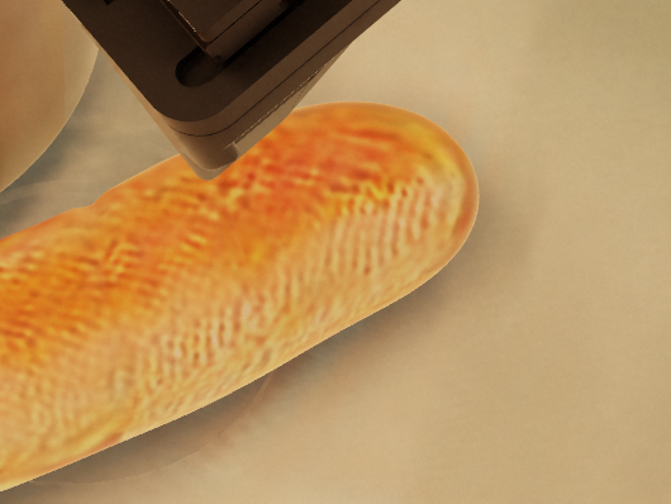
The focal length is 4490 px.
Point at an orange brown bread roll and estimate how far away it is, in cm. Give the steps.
Position in the image: (312, 223)
Endpoints: (77, 207), (175, 419)
Span in the image = sqrt((175 - 77)^2 + (419 - 207)^2) = 234 px
True span: about 3.1 cm
Depth = focal length * true span / span in the image = 4490 * 3.1 / 234 = 59.5 cm
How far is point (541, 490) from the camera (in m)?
0.60
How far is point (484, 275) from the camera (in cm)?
62.5
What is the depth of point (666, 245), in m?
0.63
